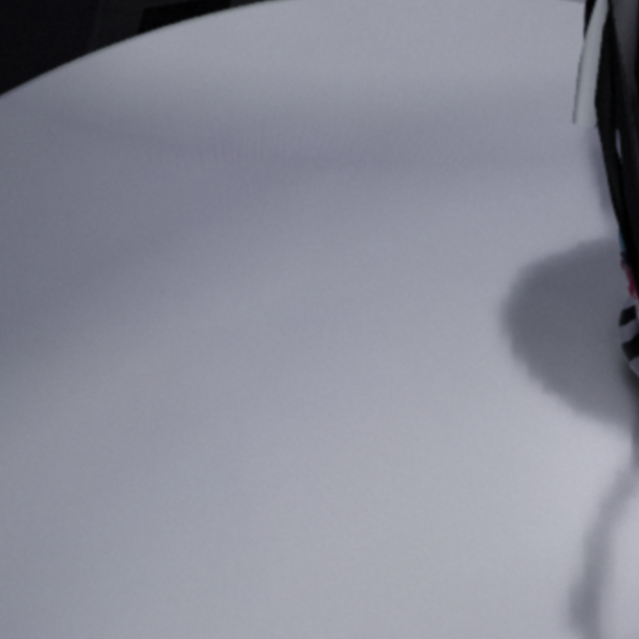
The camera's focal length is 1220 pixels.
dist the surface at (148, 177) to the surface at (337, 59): 189 mm.
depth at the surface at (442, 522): 688 mm.
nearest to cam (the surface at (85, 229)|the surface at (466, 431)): The surface at (466, 431).
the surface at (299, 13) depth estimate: 1066 mm.
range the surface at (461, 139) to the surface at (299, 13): 242 mm.
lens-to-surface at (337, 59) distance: 1007 mm.
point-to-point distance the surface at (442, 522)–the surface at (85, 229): 394 mm.
